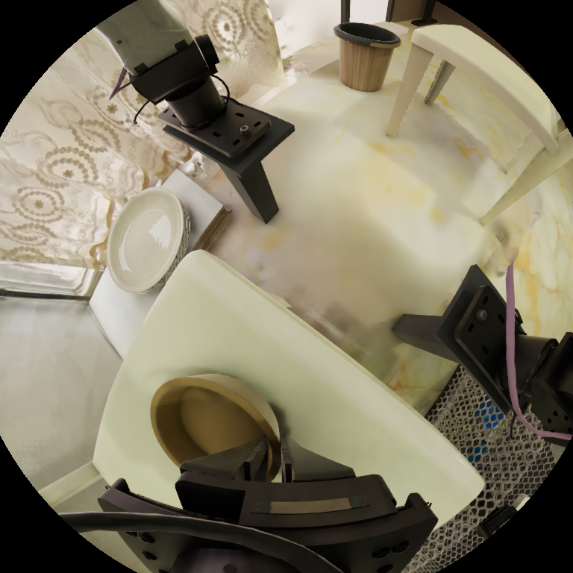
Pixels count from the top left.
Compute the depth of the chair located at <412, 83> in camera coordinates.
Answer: Approx. 328 mm
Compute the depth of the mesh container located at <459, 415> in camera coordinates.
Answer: Approx. 475 mm
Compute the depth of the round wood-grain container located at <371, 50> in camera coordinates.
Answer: Approx. 402 mm
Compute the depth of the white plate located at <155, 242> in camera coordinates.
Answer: Approx. 549 mm
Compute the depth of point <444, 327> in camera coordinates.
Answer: Approx. 197 mm
